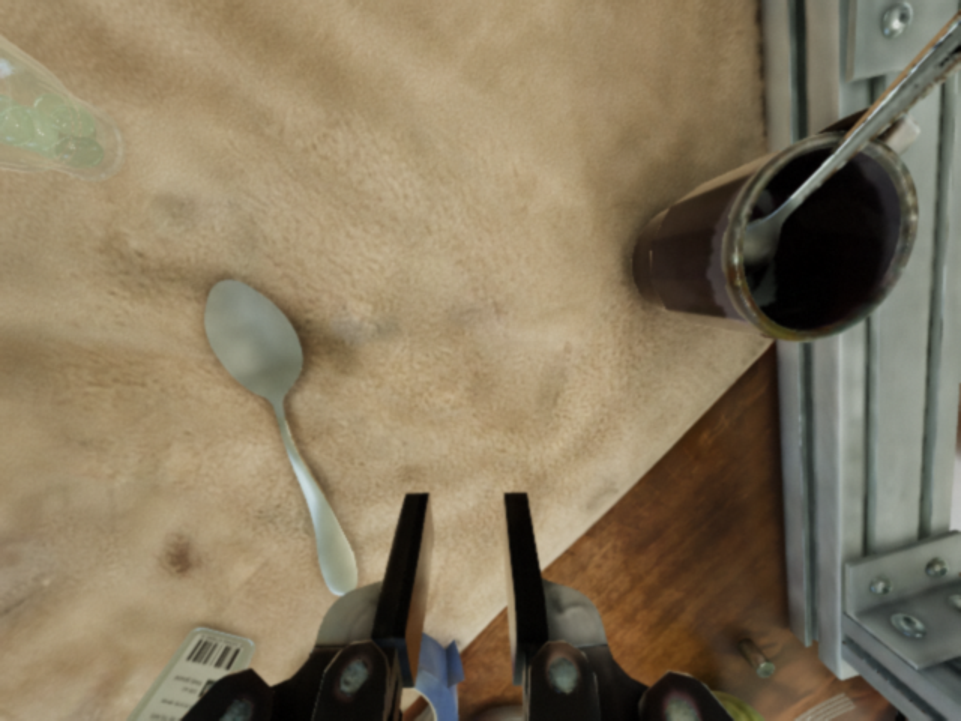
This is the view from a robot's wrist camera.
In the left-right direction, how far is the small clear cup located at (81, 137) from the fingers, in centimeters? 16.8 centimeters left, roughly.
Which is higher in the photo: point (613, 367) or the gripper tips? In the photo, point (613, 367) appears higher than the gripper tips.
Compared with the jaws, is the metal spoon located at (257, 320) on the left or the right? Left, judging by the image.
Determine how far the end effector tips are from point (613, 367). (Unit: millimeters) About 155 millimeters.
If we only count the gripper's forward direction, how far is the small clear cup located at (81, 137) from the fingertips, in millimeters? 109 millimeters along the approach axis.
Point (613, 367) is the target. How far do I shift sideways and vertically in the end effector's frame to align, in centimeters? Shift 8.8 centimeters right and 2.0 centimeters down.
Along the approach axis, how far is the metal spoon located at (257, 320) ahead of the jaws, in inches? 4.2 inches more.
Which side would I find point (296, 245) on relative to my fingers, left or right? left
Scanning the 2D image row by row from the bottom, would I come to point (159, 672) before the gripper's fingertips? Yes.
